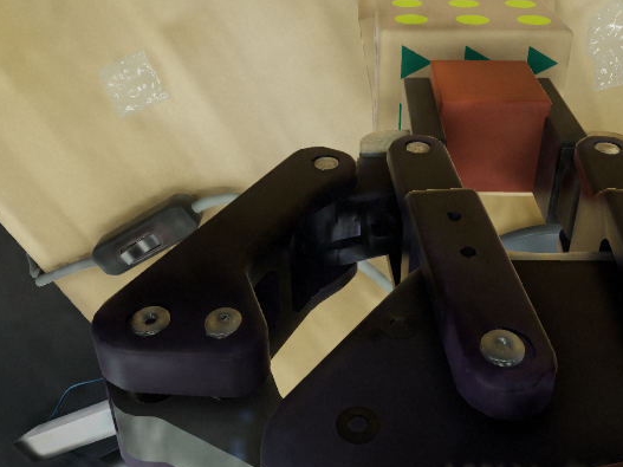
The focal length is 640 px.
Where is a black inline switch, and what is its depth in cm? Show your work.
Location: (159, 234)
Edge pixels: (136, 216), (157, 253)
Apparent size = √((157 - 136)² + (253 - 216)²) = 43 px
Actual size ≈ 2.3 cm
Distance from the camera = focal length · actual size / apparent size = 640 · 2.3 / 43 = 34.2 cm
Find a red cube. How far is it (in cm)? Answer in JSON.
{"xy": [495, 110], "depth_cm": 14.8}
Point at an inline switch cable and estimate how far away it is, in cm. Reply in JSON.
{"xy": [49, 277], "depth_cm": 36.6}
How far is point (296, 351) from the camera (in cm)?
40.0
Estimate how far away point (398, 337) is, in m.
0.09
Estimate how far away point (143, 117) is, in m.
0.33
